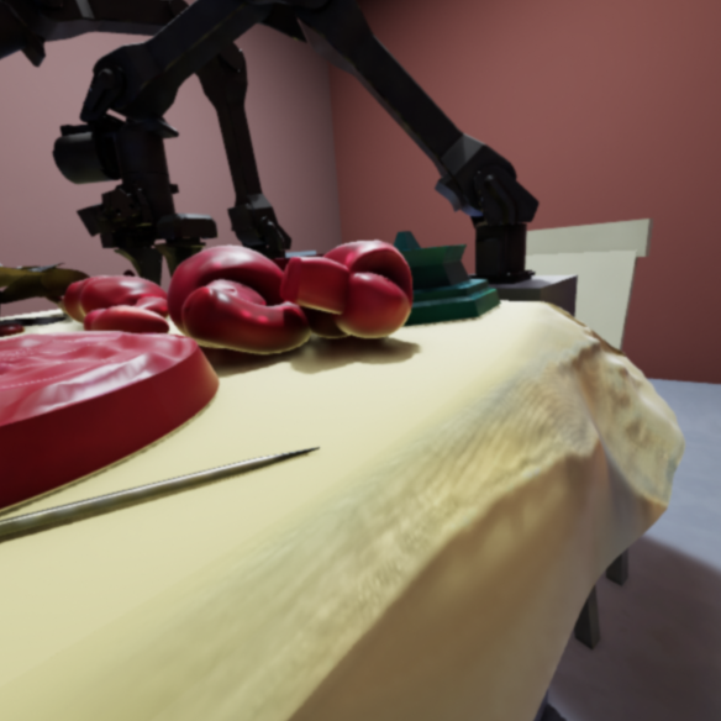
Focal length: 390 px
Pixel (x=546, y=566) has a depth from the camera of 10.9 centimetres.
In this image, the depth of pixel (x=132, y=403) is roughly 10.1 centimetres.
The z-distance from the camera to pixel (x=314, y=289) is 17.3 centimetres.
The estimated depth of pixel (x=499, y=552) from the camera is 9.6 centimetres.
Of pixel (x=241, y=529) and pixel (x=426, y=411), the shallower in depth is pixel (x=241, y=529).
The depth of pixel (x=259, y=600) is 6.1 centimetres.
